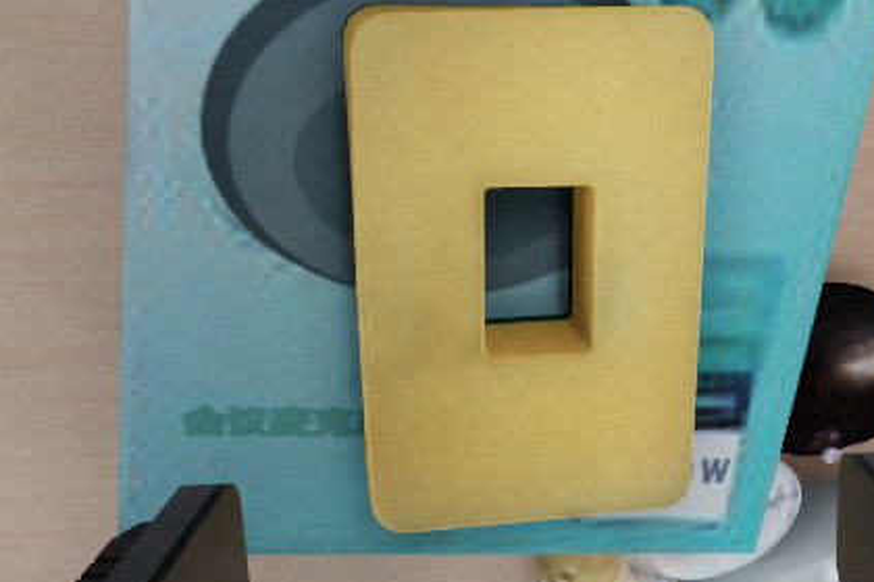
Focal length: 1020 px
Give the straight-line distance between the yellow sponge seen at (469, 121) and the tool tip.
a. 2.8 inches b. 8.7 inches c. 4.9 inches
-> a
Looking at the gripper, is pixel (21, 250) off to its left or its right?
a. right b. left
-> b
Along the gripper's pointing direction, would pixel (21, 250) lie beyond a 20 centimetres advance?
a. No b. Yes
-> a
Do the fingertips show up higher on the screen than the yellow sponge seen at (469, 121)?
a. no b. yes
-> a
